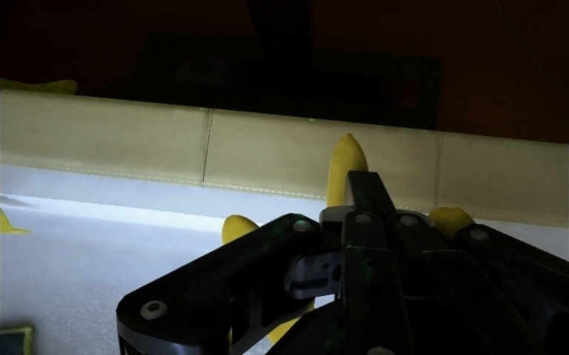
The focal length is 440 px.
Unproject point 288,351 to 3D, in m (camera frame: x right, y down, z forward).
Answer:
(0.001, 0.033, 0.083)

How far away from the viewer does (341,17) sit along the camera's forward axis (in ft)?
4.075

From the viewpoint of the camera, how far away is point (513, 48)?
1.200 metres

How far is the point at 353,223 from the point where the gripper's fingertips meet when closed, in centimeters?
5.1

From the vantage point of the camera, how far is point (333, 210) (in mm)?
143

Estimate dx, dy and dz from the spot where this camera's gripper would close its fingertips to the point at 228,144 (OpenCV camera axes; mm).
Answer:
(-67, -29, 124)

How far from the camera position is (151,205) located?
0.331 m

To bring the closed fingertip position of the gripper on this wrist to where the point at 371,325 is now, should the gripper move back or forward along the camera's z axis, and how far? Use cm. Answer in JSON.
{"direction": "back", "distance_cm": 9.2}

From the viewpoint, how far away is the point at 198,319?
0.292 ft

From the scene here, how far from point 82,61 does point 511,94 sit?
121.6 centimetres

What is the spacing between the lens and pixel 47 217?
481mm

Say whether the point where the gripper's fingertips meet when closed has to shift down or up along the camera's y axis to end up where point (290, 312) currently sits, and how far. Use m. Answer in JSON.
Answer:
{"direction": "down", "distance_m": 0.031}

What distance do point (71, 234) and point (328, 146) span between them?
34.3 cm

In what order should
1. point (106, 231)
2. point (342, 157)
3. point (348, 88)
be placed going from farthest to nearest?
1. point (348, 88)
2. point (106, 231)
3. point (342, 157)

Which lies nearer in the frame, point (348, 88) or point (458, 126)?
point (348, 88)

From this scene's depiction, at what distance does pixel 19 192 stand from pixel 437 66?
3.660 feet

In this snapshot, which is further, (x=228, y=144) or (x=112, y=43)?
(x=112, y=43)

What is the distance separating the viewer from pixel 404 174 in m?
0.287

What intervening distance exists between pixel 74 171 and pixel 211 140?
0.327ft

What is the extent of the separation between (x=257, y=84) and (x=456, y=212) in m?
1.023

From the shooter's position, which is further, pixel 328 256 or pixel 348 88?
pixel 348 88

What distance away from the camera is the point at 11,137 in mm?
310

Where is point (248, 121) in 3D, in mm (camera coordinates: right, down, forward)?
(-24, -38, 297)

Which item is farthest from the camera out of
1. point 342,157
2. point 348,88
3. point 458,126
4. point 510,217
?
point 458,126

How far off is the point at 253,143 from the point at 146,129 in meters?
0.075

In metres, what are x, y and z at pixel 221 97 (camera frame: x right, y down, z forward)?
(-0.178, -0.226, 1.249)

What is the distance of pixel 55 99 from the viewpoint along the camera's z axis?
0.309 metres
